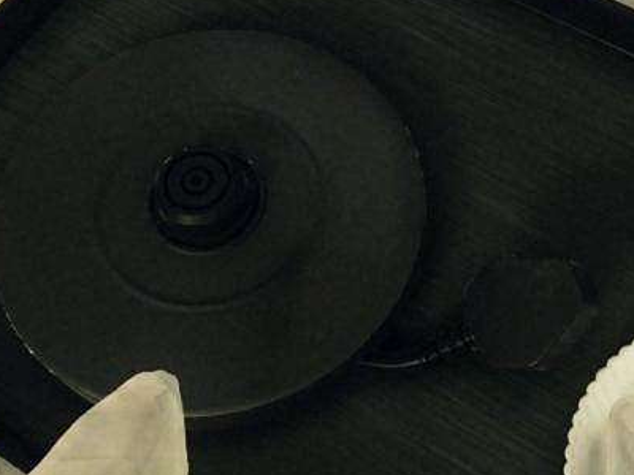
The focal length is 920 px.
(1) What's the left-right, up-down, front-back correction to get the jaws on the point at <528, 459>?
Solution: 0.038 m to the right, 0.084 m down and 0.131 m forward.
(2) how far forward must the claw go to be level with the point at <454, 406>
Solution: 0.143 m.
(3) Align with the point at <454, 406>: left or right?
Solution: Right.
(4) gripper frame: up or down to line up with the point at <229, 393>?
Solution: Down.
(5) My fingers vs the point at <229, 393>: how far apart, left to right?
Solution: 0.052 m to the left.
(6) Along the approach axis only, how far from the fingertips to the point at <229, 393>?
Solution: 0.131 m.
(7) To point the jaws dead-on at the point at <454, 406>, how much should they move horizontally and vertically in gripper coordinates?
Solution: 0.015 m to the right and 0.072 m down.
